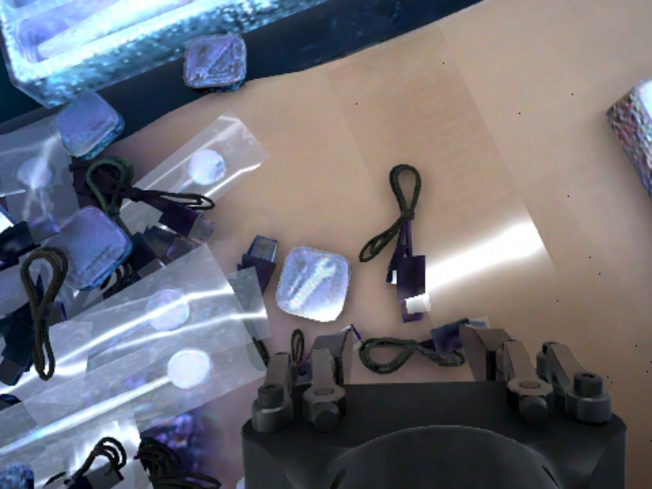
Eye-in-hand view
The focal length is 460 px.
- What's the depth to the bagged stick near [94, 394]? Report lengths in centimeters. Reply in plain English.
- It's about 24.4 cm away.
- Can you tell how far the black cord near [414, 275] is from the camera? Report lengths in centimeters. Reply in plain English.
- 26.5 cm or so.
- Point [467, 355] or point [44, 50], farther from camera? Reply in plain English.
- That would be point [44, 50].
